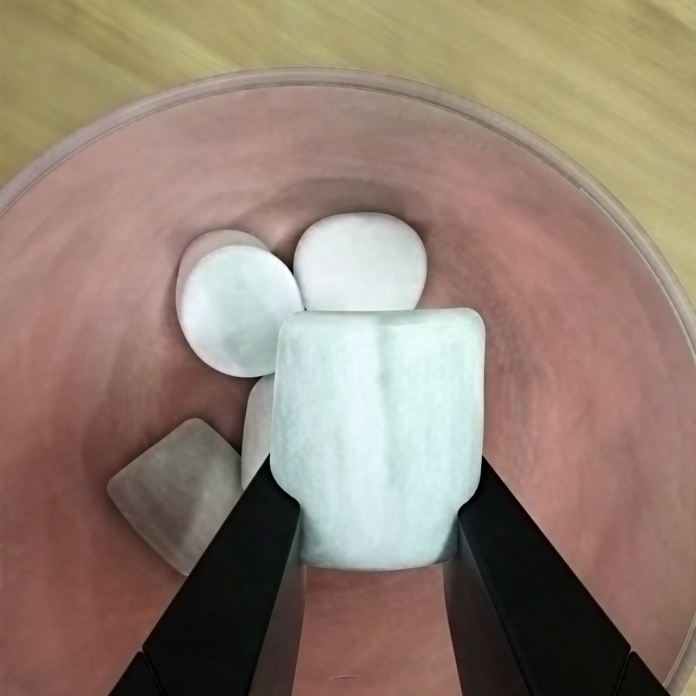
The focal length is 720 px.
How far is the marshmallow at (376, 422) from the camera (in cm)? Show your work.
Real size ≈ 2.9 cm
Edges: (374, 570), (379, 311)
Apparent size = √((379 - 374)² + (570 - 311)²) = 259 px
Distance = focal length · real size / apparent size = 720 · 2.9 / 259 = 8.1 cm
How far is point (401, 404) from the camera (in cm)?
7.8
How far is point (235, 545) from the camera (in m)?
0.076
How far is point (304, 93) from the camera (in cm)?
10.7
